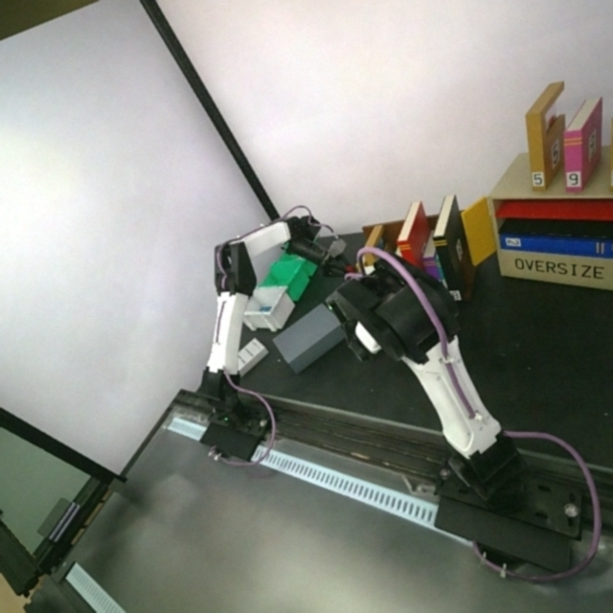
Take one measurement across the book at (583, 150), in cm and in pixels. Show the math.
Real span ≈ 15.1 cm
Opposite edges: (583, 103), (583, 190)
Span in the image = 190 - 103 = 87 px
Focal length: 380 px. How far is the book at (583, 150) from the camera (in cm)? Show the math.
Distance from the camera = focal length × real span / span in the image = 380 × 15.1 / 87 = 66.0 cm
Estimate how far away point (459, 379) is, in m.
0.462
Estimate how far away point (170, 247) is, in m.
1.158
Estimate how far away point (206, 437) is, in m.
0.980
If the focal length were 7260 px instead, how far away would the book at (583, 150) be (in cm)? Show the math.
Distance from the camera = focal length × real span / span in the image = 7260 × 15.1 / 87 = 1260.1 cm
